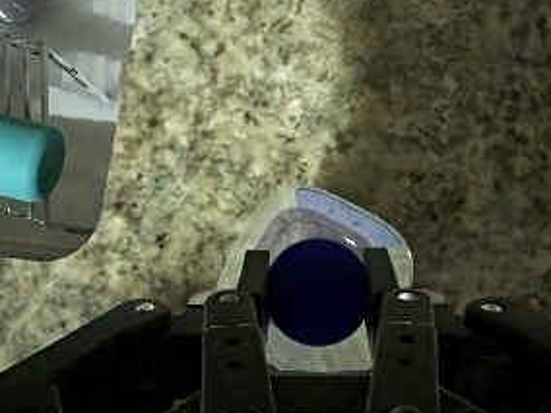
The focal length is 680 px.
The spot at [115, 202] lies at roughly 17.3 inches from the camera.
Seen from the camera, the dish brush at [24, 167] lies at a depth of 16.8 inches.
The range from the camera to the spot at [354, 94] is 17.3 inches.
